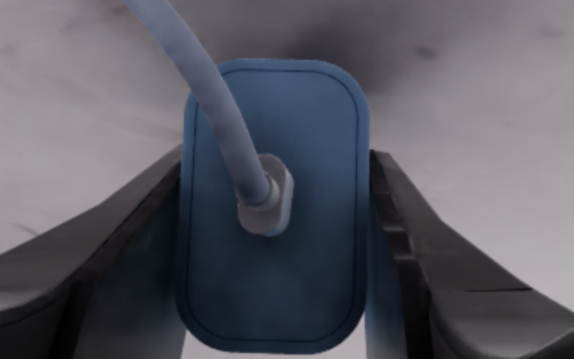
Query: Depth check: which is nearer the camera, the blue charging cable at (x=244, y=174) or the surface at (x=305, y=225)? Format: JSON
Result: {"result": "blue charging cable at (x=244, y=174)"}
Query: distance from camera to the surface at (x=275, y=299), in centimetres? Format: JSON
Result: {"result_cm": 11.9}
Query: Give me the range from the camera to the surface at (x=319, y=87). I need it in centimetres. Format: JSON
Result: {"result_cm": 12.2}
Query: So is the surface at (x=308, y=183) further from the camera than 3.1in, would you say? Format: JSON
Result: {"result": true}
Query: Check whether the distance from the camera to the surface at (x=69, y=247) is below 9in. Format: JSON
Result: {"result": true}
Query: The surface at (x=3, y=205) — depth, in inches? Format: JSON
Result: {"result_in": 8.2}
